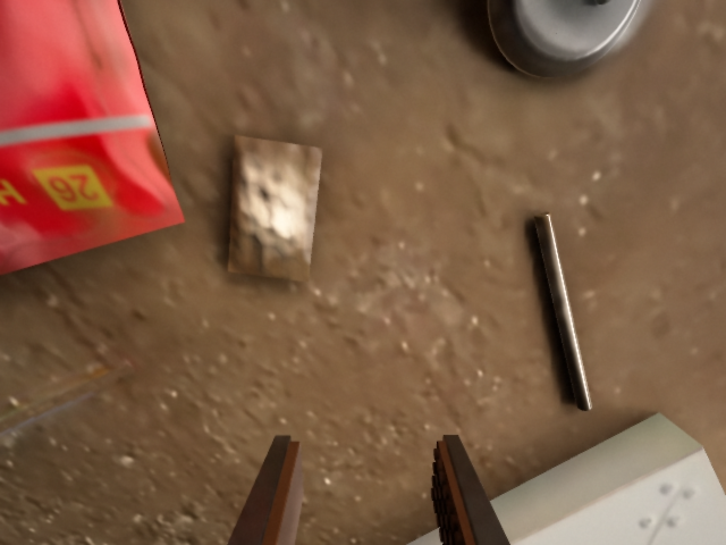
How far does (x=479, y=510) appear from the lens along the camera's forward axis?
7.9 centimetres

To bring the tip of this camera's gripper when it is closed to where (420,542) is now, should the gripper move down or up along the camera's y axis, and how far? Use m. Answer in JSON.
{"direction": "down", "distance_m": 0.076}

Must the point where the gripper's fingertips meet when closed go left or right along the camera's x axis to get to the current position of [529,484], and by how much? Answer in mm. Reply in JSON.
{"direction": "right", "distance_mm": 78}

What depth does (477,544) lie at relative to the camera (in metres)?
0.07

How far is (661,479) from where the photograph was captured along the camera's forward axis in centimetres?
14.3

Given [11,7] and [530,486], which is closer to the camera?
[11,7]

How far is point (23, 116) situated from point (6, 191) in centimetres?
2.7

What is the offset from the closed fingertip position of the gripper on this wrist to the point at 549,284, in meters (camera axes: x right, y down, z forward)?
(0.073, -0.053, 0.035)

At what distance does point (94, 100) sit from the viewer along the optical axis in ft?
0.30

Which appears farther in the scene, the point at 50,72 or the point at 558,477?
the point at 558,477

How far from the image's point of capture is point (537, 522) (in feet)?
0.49

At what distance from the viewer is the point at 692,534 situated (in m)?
0.15

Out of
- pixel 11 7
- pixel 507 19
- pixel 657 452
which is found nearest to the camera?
pixel 11 7

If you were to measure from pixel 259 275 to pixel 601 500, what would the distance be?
16.7 centimetres

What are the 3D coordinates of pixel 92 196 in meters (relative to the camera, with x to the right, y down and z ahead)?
(-0.082, -0.023, 0.106)

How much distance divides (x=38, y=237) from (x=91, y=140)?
43 mm

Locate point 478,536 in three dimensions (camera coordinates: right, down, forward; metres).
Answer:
(0.024, 0.055, 0.073)

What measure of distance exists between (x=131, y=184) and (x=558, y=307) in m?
0.16

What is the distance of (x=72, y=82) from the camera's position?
89 millimetres

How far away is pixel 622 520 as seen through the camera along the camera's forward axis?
0.15 meters

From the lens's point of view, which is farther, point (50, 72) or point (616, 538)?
point (616, 538)

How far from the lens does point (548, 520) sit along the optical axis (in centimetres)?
14.9

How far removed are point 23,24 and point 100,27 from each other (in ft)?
0.05

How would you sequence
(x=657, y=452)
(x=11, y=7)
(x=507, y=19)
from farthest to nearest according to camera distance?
(x=657, y=452)
(x=507, y=19)
(x=11, y=7)

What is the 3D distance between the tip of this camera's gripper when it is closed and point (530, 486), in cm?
10.8

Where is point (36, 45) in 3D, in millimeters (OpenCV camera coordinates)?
(-80, -56, 86)

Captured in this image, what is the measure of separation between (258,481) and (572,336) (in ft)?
0.41
